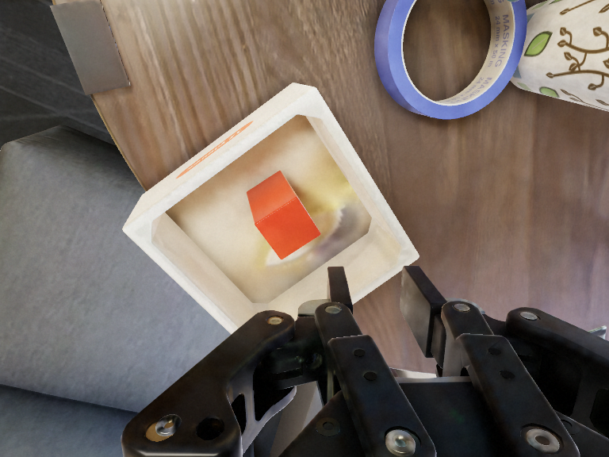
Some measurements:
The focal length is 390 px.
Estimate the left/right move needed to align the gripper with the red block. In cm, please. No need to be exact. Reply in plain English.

To line the gripper up with the red block, it needs to move 5 centimetres left.

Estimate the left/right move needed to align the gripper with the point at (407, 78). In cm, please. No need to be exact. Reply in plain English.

To line the gripper up with the point at (407, 78), it needs to move 4 centimetres right.

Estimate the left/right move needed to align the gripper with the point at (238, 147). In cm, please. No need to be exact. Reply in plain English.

To line the gripper up with the point at (238, 147), it needs to move 6 centimetres left.

